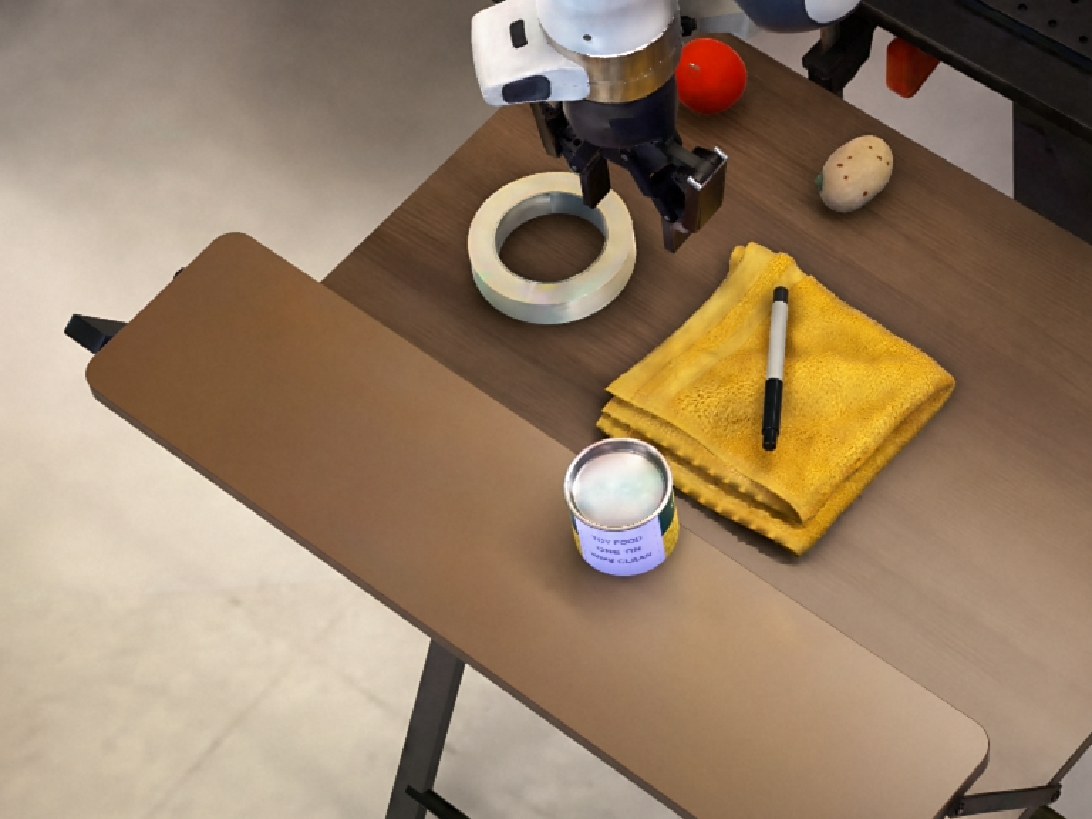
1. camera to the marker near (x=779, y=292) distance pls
~8.0 feet.
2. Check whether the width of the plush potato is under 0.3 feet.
Yes.
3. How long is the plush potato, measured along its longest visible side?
~0.2 feet.
